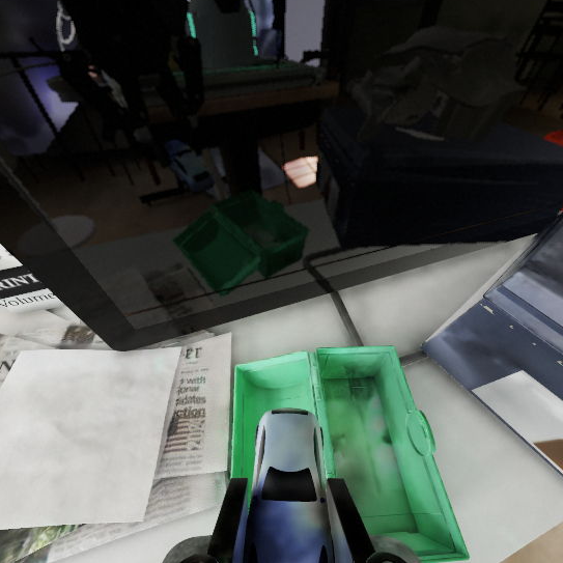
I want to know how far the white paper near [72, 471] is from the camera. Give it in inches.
7.1
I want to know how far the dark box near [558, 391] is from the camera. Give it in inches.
7.3
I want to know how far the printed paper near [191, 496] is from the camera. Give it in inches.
7.5
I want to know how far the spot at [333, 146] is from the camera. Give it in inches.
7.0
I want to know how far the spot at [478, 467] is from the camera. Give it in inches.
8.5
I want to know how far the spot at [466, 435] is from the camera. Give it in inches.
9.2
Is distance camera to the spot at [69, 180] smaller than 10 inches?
Yes
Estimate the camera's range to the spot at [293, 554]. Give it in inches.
3.0
